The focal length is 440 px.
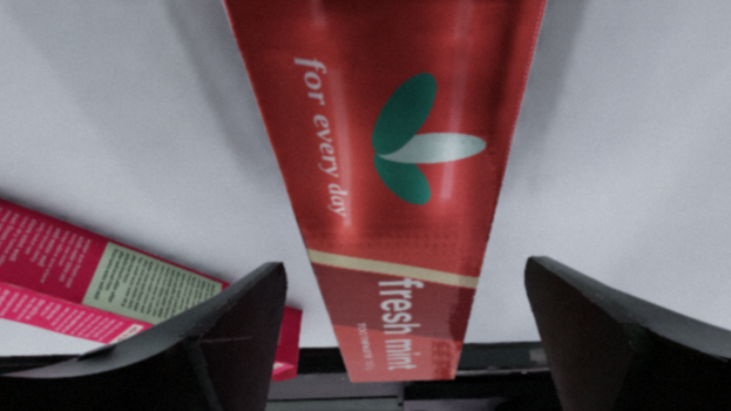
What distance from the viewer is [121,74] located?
0.124 m

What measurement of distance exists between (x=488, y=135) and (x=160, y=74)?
0.302 feet

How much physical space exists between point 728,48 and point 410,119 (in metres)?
0.097

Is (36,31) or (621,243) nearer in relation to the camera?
(36,31)

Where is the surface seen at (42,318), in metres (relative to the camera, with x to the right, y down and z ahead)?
(-0.126, 0.044, 0.173)

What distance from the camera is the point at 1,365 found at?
331 mm

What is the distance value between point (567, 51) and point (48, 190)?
0.180m

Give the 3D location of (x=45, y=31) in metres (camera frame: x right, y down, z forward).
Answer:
(-0.082, -0.045, 0.114)

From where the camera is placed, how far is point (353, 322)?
0.162 m

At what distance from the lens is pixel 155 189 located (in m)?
0.162

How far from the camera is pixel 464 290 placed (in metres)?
0.143

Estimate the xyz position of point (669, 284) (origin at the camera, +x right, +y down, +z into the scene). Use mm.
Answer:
(152, 40, 219)

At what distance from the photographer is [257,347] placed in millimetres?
123

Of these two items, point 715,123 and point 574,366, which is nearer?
point 574,366

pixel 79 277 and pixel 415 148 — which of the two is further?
pixel 79 277

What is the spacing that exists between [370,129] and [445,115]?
15mm

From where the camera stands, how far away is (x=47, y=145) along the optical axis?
145 mm

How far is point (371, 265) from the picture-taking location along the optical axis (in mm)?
130

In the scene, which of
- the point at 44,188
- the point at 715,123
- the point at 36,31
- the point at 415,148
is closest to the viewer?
the point at 415,148

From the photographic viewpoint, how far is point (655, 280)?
0.215m

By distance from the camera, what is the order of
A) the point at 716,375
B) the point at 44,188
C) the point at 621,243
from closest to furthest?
the point at 716,375 → the point at 44,188 → the point at 621,243

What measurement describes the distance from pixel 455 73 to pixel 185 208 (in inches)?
5.04

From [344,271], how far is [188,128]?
67 mm
